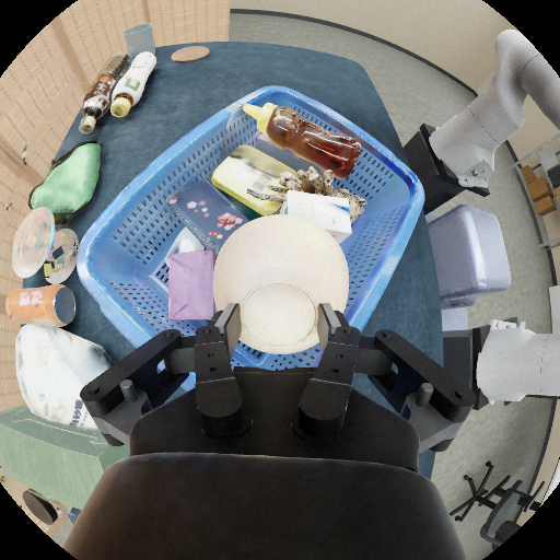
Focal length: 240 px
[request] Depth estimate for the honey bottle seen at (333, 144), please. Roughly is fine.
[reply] About 23 cm from the camera.
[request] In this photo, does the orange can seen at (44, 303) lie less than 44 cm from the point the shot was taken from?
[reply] Yes.
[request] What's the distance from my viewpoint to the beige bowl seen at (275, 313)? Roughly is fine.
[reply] Looks like 15 cm.
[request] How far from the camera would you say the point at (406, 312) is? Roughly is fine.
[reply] It's 33 cm away.
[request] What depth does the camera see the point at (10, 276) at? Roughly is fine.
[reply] Its depth is about 46 cm.
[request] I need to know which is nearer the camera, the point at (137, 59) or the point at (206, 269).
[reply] The point at (206, 269), it seems.
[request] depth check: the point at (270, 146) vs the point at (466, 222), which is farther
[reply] Looks like the point at (466, 222).
